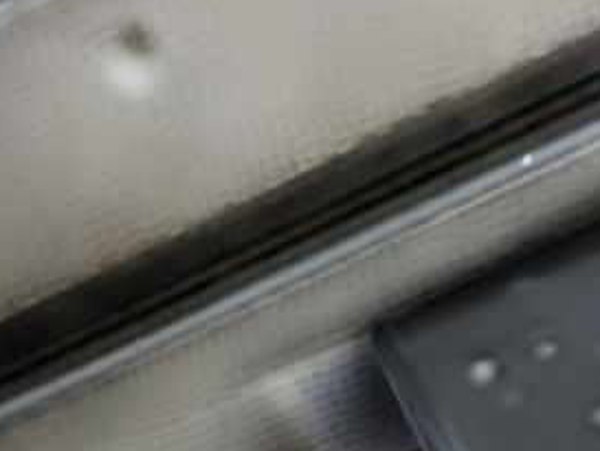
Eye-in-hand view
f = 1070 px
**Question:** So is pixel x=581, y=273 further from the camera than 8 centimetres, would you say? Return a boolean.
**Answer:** true

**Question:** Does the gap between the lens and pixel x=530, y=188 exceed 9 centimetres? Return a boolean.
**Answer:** true

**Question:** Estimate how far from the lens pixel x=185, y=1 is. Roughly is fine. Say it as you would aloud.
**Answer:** ten centimetres

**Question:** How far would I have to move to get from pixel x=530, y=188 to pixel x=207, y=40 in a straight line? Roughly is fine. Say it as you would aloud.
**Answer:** four centimetres

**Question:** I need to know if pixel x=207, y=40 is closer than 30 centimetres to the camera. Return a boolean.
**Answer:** true

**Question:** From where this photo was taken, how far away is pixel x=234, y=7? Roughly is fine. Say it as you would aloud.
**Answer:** eleven centimetres

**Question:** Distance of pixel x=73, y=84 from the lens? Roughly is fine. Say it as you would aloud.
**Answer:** eleven centimetres

